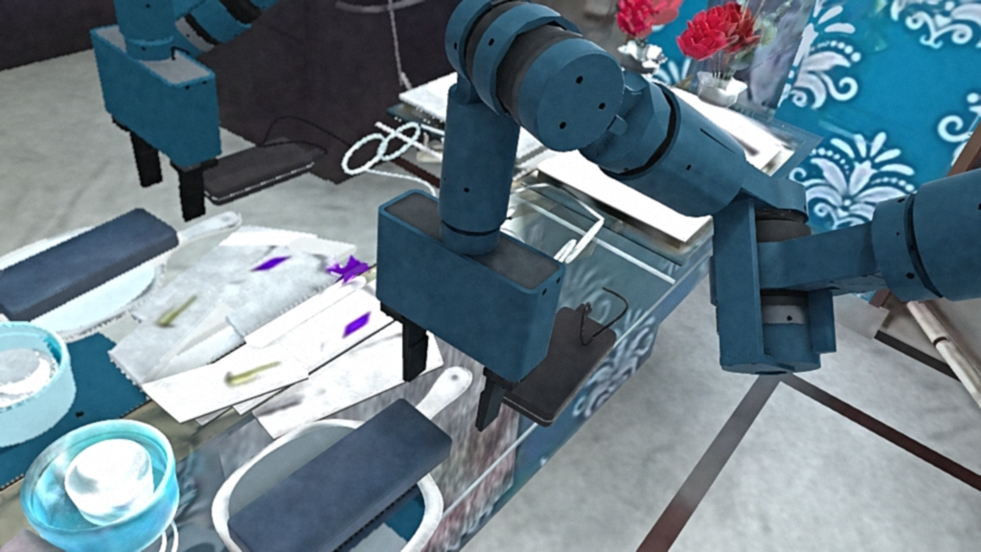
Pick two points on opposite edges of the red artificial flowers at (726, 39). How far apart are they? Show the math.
Real size ≈ 10.7 cm
Opposite edges: (692, 21), (753, 54)
Size in the image = √((753 − 692)² + (54 − 21)²) = 69 px
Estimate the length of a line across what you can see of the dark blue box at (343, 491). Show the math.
Real size ≈ 6.6 cm
Opposite edges: (318, 455), (366, 524)
Size in the image = √((366 − 318)² + (524 − 455)²) = 84 px
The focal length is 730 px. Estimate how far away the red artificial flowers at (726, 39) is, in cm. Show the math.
Distance from the camera = focal length × real size / size in the image = 730 × 10.7 / 69 = 113.2 cm
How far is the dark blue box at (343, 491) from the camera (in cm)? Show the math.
Distance from the camera = focal length × real size / size in the image = 730 × 6.6 / 84 = 57.4 cm
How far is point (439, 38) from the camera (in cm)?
69.7
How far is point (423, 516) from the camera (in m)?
0.56
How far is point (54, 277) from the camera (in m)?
0.49
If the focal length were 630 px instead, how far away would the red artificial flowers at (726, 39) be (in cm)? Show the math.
Distance from the camera = focal length × real size / size in the image = 630 × 10.7 / 69 = 97.7 cm
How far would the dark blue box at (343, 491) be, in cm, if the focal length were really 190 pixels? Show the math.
Distance from the camera = focal length × real size / size in the image = 190 × 6.6 / 84 = 14.9 cm
